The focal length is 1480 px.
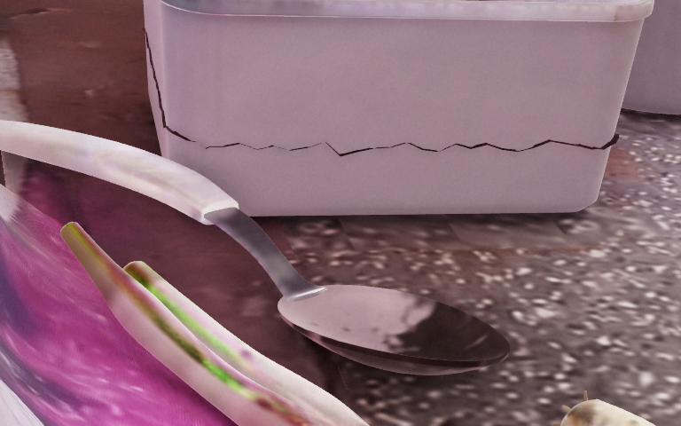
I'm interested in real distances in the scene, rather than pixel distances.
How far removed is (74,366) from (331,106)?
0.116 meters

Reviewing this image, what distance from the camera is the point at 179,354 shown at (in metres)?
0.285

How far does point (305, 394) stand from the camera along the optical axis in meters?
0.289

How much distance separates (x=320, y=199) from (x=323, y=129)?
0.020 meters

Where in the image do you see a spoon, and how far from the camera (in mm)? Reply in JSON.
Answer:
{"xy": [372, 331], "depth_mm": 329}

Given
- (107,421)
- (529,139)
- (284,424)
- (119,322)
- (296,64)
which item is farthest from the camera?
(529,139)

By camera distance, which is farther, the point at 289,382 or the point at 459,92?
the point at 459,92

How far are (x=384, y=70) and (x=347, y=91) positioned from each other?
11 millimetres

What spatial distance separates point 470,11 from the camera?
0.358 m

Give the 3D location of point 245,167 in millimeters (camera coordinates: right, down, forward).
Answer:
(-24, -11, 370)

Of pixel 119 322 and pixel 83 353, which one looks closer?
pixel 83 353

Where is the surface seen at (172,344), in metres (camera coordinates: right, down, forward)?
(-0.032, 0.025, 0.286)

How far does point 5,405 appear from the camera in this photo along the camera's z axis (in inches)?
5.08

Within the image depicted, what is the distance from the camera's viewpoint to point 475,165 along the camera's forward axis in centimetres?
38.2

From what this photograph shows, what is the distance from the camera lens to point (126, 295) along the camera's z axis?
29.2 cm

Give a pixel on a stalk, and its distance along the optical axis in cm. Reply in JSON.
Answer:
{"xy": [183, 359], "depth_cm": 28.5}

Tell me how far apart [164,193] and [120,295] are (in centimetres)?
6.2

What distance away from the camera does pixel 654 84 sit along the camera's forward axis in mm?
468

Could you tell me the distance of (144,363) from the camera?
0.293 meters
